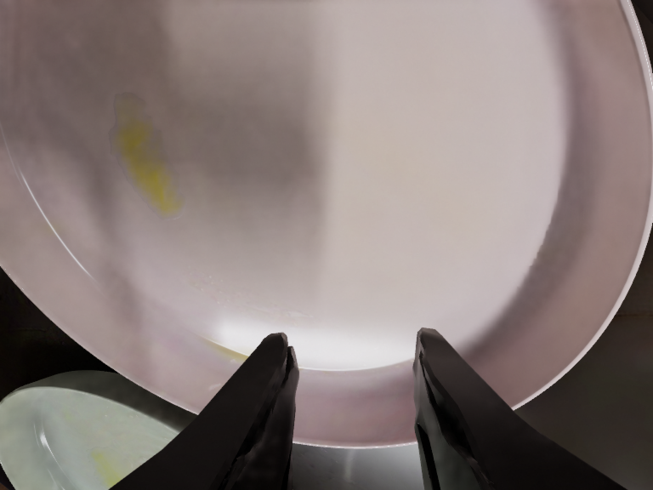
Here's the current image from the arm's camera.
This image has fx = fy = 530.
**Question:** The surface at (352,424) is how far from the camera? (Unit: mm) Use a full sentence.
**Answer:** Seen from the camera, the surface at (352,424) lies at a depth of 179 mm.

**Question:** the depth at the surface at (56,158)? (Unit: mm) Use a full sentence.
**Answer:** The picture puts the surface at (56,158) at a depth of 165 mm.

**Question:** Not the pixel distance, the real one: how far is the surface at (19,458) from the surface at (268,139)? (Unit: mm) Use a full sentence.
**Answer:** The surface at (19,458) and the surface at (268,139) sit about 260 mm from each other.

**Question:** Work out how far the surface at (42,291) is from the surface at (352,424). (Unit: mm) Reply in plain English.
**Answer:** Straight-line distance, the surface at (42,291) to the surface at (352,424): 114 mm.

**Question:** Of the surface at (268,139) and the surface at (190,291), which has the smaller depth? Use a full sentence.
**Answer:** From the camera's viewpoint, the closer of the surface at (268,139) and the surface at (190,291) is the surface at (268,139).

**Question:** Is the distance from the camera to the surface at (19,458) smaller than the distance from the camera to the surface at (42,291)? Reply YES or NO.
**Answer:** NO

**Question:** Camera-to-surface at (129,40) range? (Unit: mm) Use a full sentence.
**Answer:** From where the picture was taken, the surface at (129,40) is about 135 mm away.

